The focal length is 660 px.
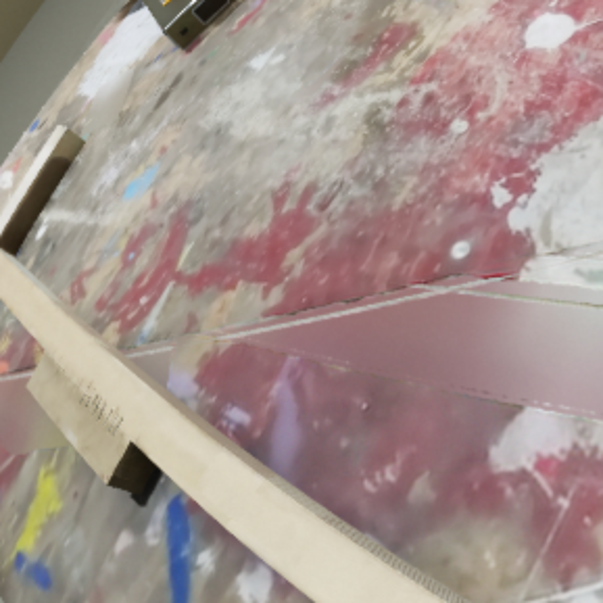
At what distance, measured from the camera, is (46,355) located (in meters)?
0.348

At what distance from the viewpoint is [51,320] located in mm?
361

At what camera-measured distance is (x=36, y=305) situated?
37.9 cm

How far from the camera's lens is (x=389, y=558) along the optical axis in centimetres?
19.8

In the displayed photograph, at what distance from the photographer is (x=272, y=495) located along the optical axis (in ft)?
0.732

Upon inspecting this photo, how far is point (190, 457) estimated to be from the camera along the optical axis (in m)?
0.253

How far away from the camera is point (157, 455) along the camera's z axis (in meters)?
0.264

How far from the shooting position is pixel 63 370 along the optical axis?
0.333 meters
